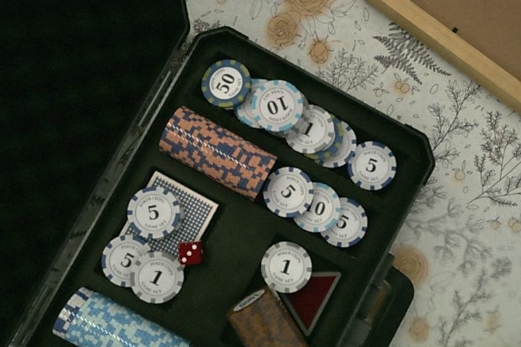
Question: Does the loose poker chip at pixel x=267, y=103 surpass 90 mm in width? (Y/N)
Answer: N

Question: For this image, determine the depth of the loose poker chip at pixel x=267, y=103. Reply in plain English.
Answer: In this image, the depth of the loose poker chip at pixel x=267, y=103 is roughly 312 mm.

